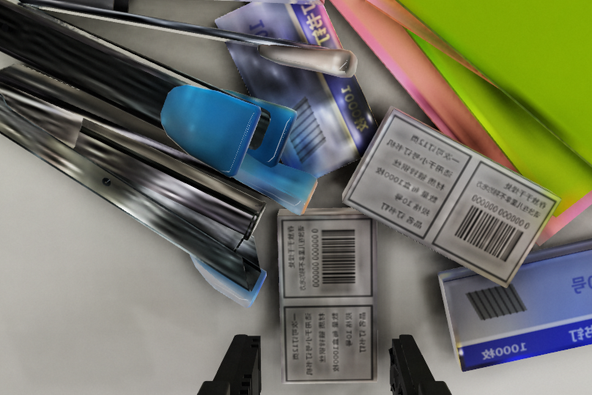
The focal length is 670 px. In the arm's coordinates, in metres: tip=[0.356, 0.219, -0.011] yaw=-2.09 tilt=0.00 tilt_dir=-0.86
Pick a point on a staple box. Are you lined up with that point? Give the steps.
Staple box: at (320, 303)
Where the gripper would land: (323, 349)
Gap right in the image ≈ -0.001 m
Gap up in the image ≈ 0.014 m
Image right, in the arm's axes = (cos(yaw), sin(yaw)) = (cos(-2.09), sin(-2.09)) = (-0.496, -0.868)
Image up, in the arm's axes = (-sin(yaw), cos(yaw)) = (0.868, -0.496)
Move = gap right × image right + gap up × image up = -0.001 × (-0.496, -0.868) + 0.014 × (0.868, -0.496) = (0.013, -0.006) m
New position = tip + move = (0.356, 0.219) + (0.013, -0.006) = (0.369, 0.213) m
Length of the move = √(0.013² + (-0.006)²) = 0.014 m
Lined up (within 0.02 m)? 0.014 < 0.02, so yes
